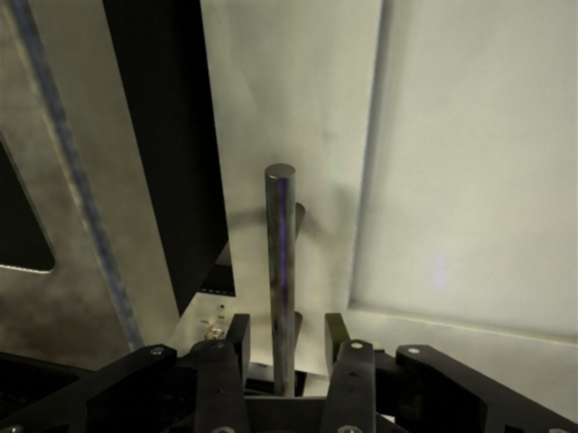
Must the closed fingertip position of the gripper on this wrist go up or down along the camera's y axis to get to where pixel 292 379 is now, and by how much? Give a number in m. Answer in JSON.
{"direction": "down", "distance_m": 0.034}

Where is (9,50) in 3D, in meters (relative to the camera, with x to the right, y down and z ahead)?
(-0.068, -0.040, 0.096)

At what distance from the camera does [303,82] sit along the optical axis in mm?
155

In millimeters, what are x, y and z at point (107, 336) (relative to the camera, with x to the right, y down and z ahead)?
(-73, 48, 159)

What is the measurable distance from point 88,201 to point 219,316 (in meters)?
0.518

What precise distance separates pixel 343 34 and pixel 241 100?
0.049 m

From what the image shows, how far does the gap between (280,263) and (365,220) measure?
5.2cm

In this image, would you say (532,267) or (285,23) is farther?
(532,267)

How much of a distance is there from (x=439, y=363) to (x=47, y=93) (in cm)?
13.4

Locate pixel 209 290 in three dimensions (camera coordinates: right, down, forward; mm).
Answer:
(-120, 113, 600)

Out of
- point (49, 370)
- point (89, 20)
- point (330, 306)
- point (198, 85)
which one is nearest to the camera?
point (89, 20)

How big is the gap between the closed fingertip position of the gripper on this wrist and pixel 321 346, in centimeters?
7.1

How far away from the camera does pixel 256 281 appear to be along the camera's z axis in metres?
0.225

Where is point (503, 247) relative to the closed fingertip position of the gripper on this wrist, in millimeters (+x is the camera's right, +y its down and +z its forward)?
(101, -41, 2)

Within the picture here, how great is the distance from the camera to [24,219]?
0.132 meters

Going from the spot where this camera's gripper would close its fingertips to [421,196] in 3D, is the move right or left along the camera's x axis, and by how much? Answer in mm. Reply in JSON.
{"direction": "right", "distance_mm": 60}

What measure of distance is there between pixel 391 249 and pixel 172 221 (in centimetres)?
10.8

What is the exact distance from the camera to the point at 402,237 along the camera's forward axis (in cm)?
19.4

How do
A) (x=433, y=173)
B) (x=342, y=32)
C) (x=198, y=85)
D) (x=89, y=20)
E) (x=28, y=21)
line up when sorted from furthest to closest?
(x=198, y=85), (x=433, y=173), (x=342, y=32), (x=89, y=20), (x=28, y=21)

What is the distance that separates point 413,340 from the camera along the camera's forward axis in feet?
0.737

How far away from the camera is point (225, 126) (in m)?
0.174

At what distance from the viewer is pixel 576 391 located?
0.722 feet

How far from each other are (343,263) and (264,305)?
60mm

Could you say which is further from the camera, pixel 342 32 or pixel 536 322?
pixel 536 322

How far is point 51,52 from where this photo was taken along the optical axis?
0.340 feet

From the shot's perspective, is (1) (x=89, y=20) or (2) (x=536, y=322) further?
(2) (x=536, y=322)

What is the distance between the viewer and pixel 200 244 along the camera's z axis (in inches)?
8.57
